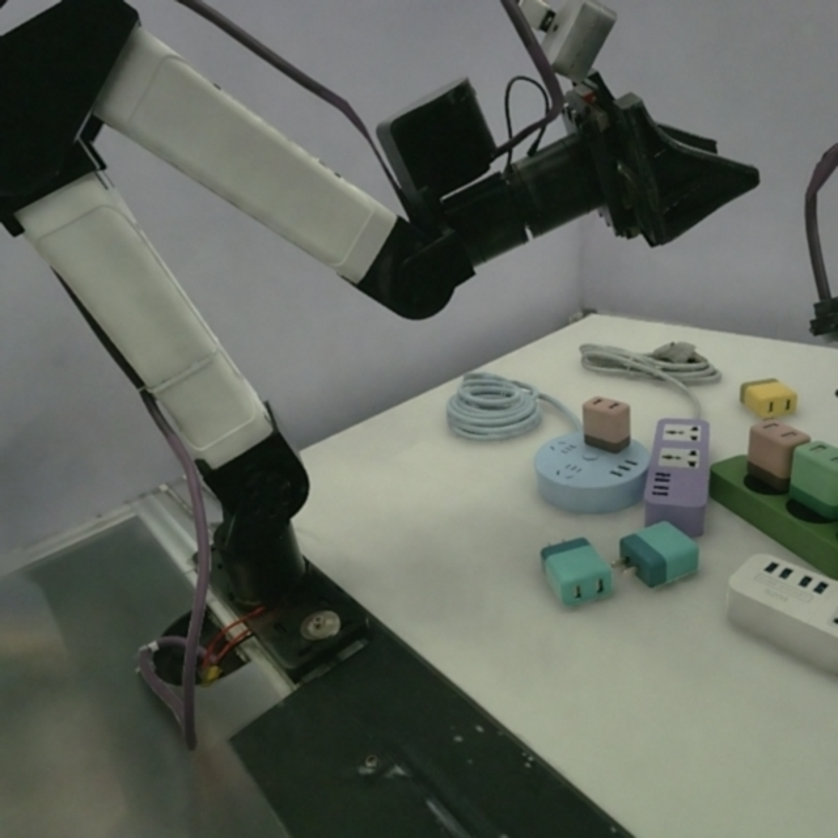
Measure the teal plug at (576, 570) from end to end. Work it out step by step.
True span: about 4.9 cm
Opposite edges: (568, 540), (585, 600)
Apparent span = sqrt((585 - 568)^2 + (600 - 540)^2) = 62 px
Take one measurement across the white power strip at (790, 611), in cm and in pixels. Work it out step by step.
True span: about 5.8 cm
Opposite edges: (774, 645), (811, 570)
Apparent span = sqrt((811 - 774)^2 + (645 - 570)^2) = 84 px
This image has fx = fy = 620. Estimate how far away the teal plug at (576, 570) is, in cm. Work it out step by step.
Distance from the camera = focal length * true span / apparent span = 620 * 4.9 / 62 = 49.0 cm
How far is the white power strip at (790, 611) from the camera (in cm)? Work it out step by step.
Distance from the camera = focal length * true span / apparent span = 620 * 5.8 / 84 = 42.8 cm
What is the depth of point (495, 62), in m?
0.912
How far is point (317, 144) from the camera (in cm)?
76.8
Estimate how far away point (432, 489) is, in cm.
65.4
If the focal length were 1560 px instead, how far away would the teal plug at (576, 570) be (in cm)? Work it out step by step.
Distance from the camera = focal length * true span / apparent span = 1560 * 4.9 / 62 = 123.3 cm
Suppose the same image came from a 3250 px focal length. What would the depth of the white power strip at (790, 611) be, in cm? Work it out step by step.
Distance from the camera = focal length * true span / apparent span = 3250 * 5.8 / 84 = 224.4 cm
